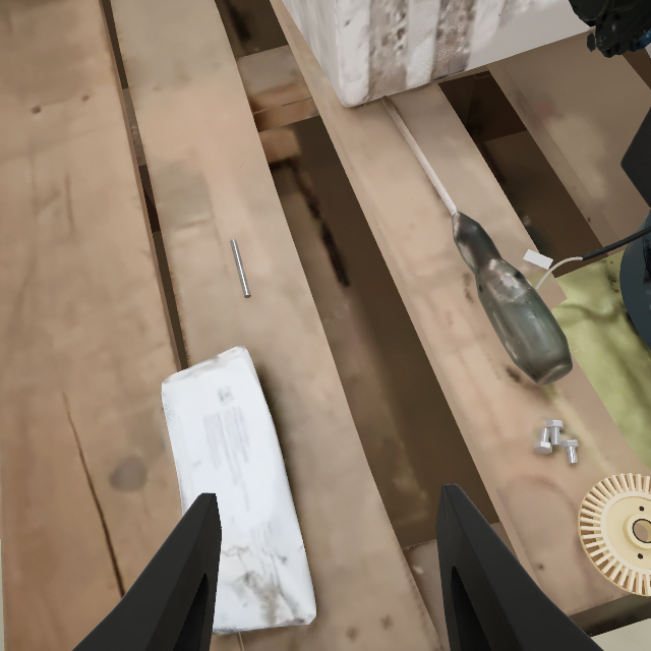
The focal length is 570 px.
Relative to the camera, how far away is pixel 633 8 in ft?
0.844

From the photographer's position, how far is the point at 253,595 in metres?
0.276

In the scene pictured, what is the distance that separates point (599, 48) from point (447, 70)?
17.6 centimetres

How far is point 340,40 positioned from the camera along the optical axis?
1.303ft

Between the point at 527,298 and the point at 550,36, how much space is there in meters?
0.265

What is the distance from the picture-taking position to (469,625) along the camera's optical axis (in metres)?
0.102

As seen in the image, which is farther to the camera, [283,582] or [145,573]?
[283,582]

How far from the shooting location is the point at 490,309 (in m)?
0.341

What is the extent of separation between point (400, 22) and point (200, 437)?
0.313 m

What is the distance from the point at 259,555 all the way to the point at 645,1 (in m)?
0.315

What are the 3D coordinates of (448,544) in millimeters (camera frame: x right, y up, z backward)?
(24, -42, -109)

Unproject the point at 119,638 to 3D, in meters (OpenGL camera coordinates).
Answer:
(-0.028, -0.042, -0.077)

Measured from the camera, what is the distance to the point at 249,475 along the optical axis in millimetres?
298

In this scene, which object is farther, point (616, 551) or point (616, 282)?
point (616, 282)

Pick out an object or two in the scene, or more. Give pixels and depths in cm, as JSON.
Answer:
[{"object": "dark handled screwdriver", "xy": [523, 344], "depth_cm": 32.1}, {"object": "white rectangular package", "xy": [227, 406], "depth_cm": 31.7}]

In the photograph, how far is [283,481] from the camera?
1.005 feet

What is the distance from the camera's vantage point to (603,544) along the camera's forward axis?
0.293 meters

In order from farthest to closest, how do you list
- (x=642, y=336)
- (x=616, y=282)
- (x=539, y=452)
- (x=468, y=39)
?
(x=468, y=39), (x=616, y=282), (x=642, y=336), (x=539, y=452)
